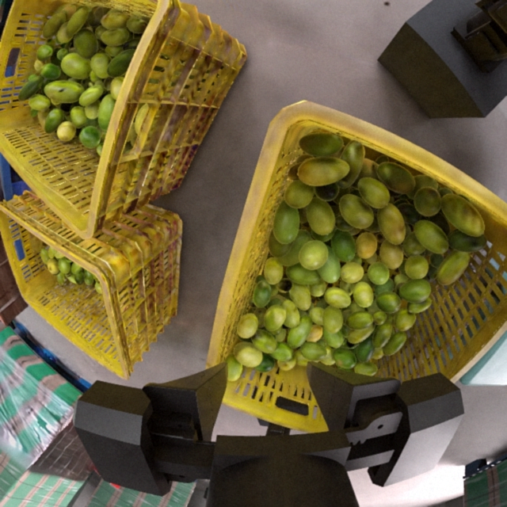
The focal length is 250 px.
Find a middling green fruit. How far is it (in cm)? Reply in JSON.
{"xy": [387, 300], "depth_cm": 39.5}
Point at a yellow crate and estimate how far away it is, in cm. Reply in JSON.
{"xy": [165, 237], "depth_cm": 52.6}
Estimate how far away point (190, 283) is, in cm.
65.9
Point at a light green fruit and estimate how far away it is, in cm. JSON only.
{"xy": [317, 256], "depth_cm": 36.7}
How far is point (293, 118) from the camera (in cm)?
17.9
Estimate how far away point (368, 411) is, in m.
0.092
